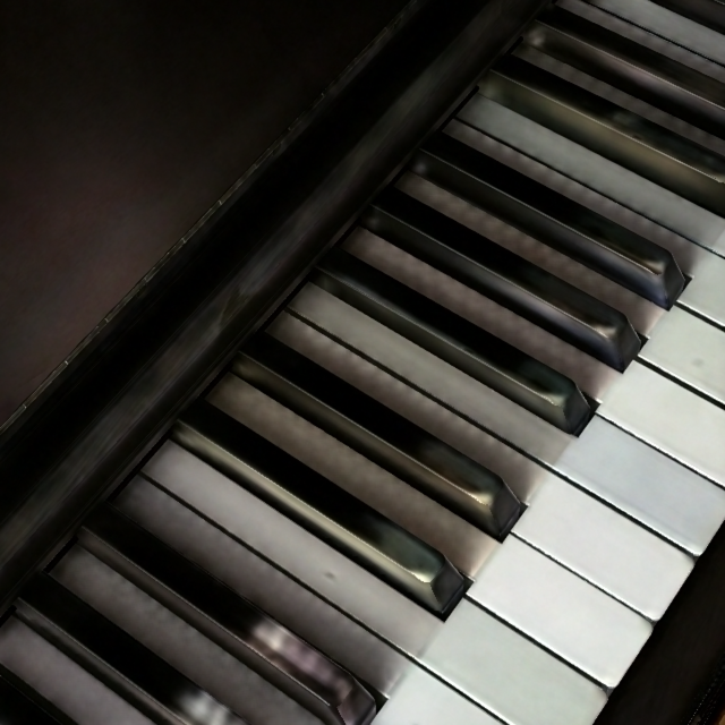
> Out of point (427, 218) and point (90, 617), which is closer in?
Point (90, 617) is the nearer one.
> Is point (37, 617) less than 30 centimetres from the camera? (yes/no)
no
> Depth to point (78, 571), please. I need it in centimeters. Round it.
Roughly 40 centimetres.
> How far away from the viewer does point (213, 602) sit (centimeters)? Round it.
Depth: 38 centimetres.
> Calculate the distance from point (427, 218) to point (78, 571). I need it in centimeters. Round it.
Close to 15 centimetres.
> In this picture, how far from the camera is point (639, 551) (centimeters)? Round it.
39 centimetres or so.
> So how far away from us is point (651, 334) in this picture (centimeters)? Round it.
It's roughly 43 centimetres from the lens.
